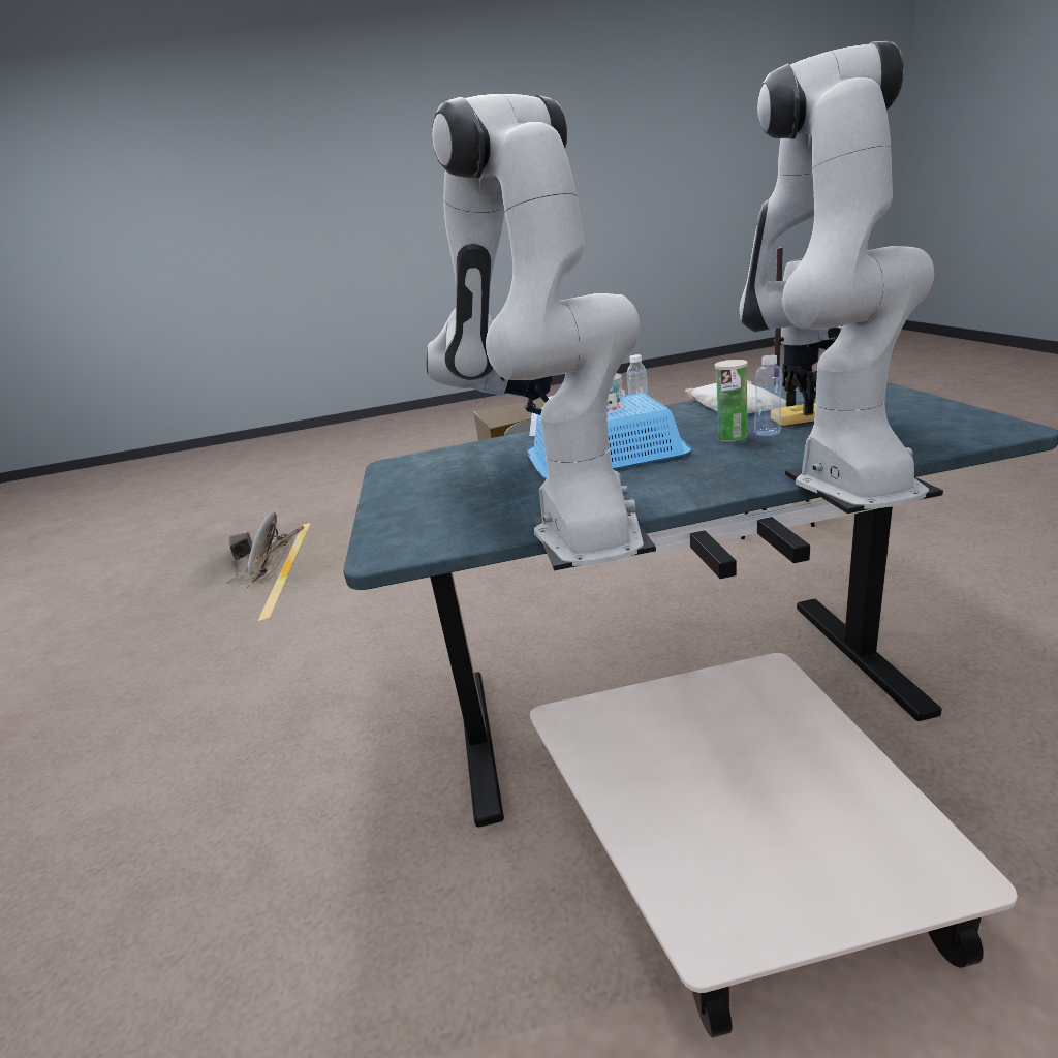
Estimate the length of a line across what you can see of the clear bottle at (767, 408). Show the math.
Physical size ≈ 15.7 cm
Edges: (767, 435), (769, 364)
Size in pixels = √((769 − 767)² + (435 − 364)²) = 71 px
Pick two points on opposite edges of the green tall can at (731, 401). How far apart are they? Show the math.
Physical size ≈ 16.7 cm
Edges: (731, 369), (732, 444)
Size in pixels = √((732 − 731)² + (444 − 369)²) = 75 px
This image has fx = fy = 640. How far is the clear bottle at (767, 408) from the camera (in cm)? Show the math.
Distance from the camera = focal length × physical size / size in pixels = 640 × 15.7 / 71 = 141.5 cm
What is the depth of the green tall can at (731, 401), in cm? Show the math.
Distance from the camera = focal length × physical size / size in pixels = 640 × 16.7 / 75 = 142.5 cm
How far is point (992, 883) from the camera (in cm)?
103.4
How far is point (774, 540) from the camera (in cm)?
111.7
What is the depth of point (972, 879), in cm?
104.4
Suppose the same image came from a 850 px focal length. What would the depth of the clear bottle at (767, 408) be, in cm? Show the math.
Distance from the camera = focal length × physical size / size in pixels = 850 × 15.7 / 71 = 188.0 cm
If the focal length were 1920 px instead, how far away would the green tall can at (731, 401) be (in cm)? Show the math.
Distance from the camera = focal length × physical size / size in pixels = 1920 × 16.7 / 75 = 427.5 cm
